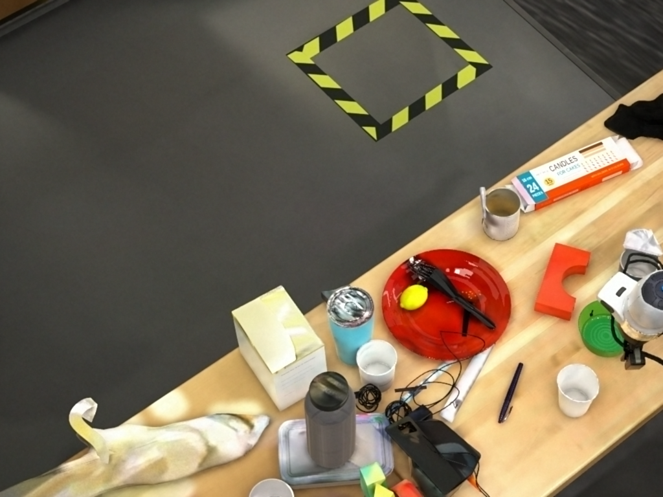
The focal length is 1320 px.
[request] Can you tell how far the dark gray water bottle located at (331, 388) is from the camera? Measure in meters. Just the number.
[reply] 2.27
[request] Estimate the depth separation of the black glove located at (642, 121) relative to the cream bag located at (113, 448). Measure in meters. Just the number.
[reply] 0.41
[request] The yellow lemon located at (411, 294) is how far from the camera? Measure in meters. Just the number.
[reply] 2.66
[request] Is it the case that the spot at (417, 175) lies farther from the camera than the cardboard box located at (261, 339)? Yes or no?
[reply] yes
